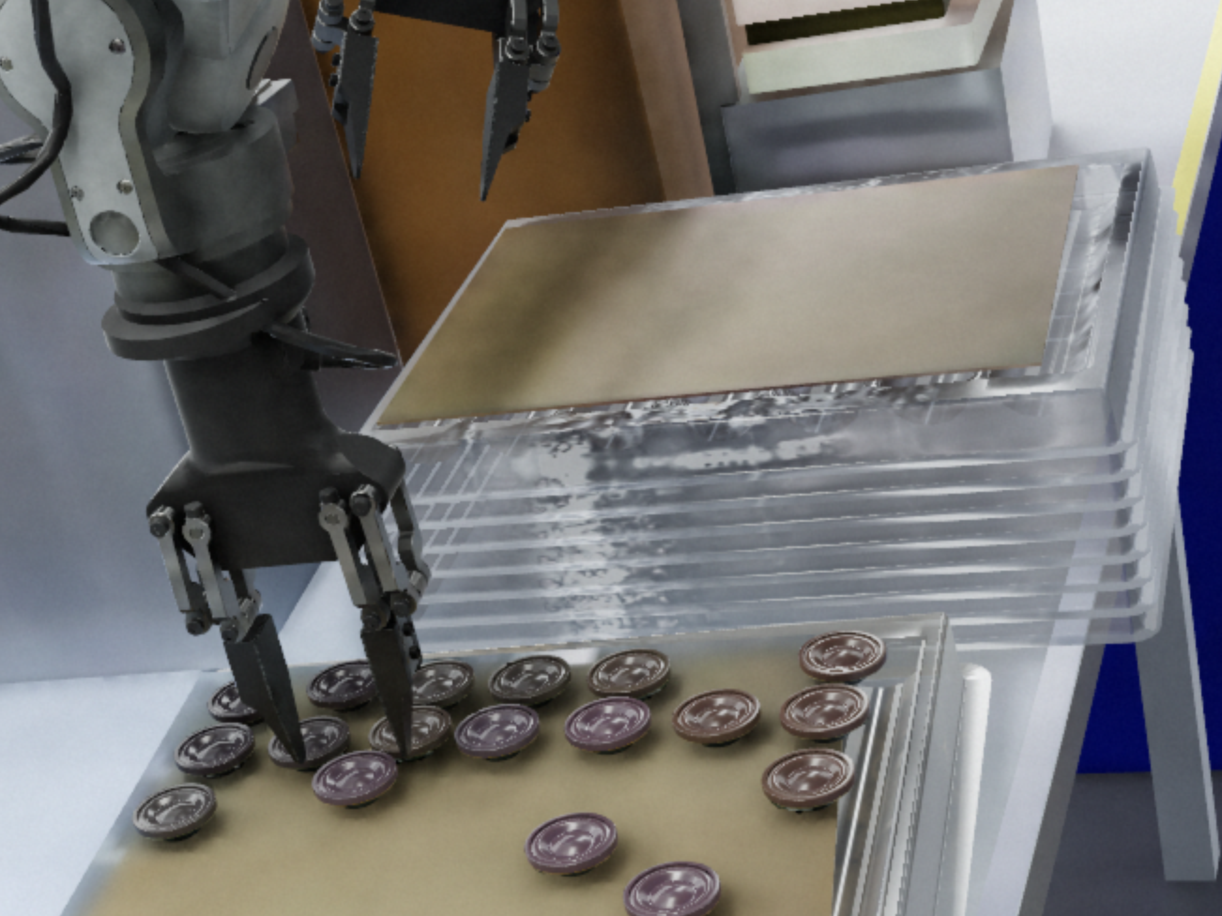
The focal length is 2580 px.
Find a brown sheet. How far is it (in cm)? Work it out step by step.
Location: (764, 331)
Edge pixels: (433, 334), (1060, 264)
Span in pixels = √((1060 − 433)² + (334 − 264)²) = 631 px
Physical span ≈ 27.8 cm
Depth = focal length × physical span ÷ span in pixels = 2580 × 27.8 ÷ 631 = 113.7 cm
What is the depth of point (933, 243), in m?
1.137
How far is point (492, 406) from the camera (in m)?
1.092
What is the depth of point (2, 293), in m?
1.131
